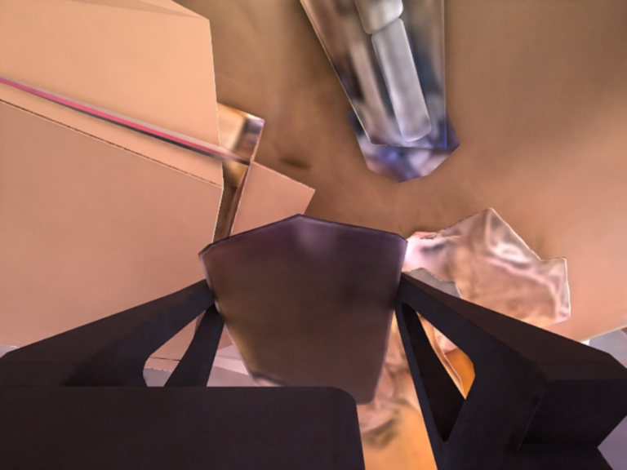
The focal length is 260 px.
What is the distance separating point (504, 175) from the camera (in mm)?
287

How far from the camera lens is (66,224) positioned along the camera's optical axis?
209 mm

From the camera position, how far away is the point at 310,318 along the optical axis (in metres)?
0.12

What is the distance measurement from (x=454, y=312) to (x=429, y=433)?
0.163 ft

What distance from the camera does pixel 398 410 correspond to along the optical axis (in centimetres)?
40.4

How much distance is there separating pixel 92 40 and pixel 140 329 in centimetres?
17.6

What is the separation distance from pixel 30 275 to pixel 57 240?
7.1 cm

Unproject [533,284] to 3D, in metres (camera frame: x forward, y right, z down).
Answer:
(0.359, 0.299, 0.067)

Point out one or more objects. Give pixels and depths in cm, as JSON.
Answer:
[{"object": "small plastic packet", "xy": [389, 40], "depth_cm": 17.7}]

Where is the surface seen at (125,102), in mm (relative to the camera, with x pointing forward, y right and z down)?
(160, -114, -80)

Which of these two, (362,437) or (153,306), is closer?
(153,306)

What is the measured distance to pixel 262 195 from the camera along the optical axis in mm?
225

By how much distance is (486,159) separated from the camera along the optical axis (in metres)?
0.27

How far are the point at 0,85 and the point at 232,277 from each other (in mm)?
179

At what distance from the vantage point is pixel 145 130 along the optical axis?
0.16m

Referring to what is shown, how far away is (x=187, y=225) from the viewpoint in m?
0.21

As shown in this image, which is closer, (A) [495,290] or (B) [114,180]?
(B) [114,180]

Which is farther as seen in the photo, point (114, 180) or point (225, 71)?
point (225, 71)
